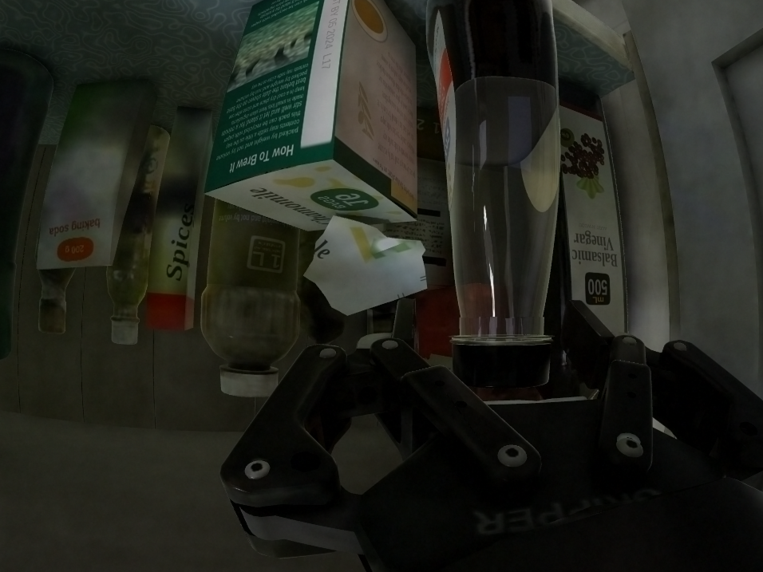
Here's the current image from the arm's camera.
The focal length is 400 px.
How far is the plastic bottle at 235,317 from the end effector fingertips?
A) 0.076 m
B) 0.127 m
B)
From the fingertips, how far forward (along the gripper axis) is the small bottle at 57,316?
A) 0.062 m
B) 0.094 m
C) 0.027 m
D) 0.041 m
D)
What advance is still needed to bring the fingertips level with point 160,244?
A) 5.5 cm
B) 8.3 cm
B)
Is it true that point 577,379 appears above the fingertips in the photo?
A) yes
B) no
B)
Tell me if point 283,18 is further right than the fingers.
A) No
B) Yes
A)
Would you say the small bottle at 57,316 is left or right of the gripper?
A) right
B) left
B)
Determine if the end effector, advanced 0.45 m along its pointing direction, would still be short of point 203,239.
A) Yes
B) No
B)
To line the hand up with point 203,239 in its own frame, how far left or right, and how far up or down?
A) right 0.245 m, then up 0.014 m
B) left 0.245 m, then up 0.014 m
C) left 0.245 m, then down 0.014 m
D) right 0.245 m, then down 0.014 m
C)
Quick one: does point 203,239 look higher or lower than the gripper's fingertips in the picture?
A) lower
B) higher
B)
